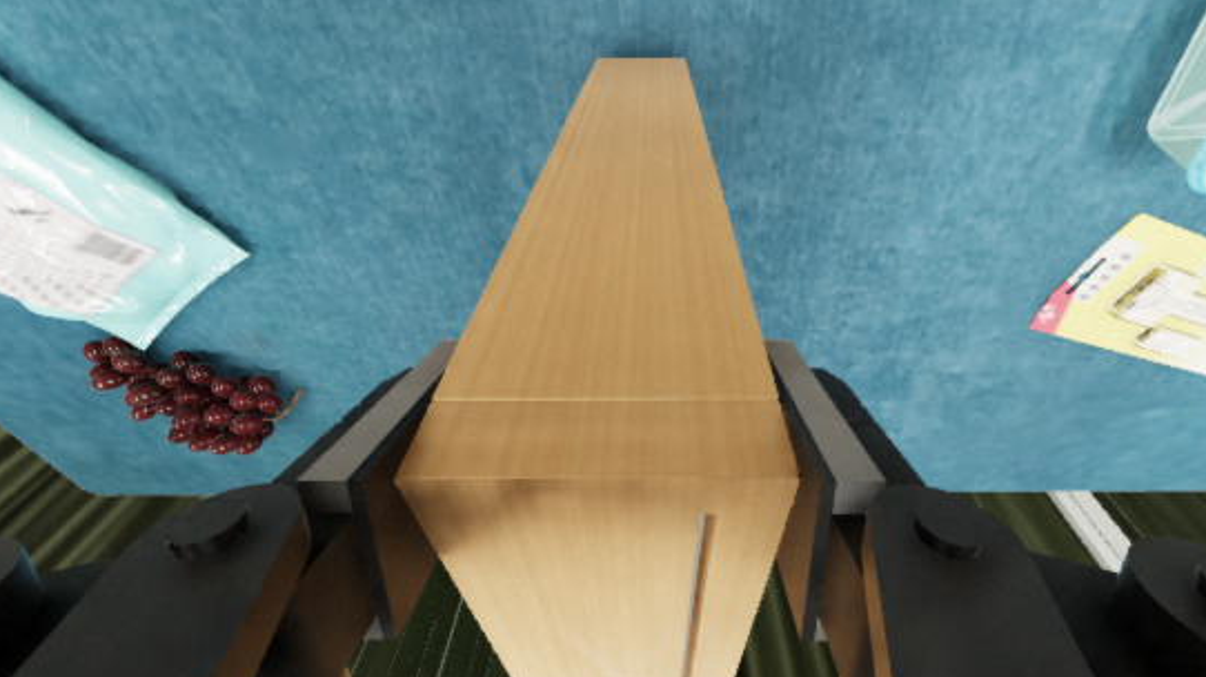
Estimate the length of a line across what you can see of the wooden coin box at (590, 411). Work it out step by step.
Physical size: about 4.8 cm
Edges: (449, 364), (800, 482)
Size in pixels = sqrt((800 - 449)^2 + (482 - 364)^2) = 370 px
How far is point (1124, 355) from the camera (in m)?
0.379
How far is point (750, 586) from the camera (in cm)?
6.9
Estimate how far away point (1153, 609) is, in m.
0.034
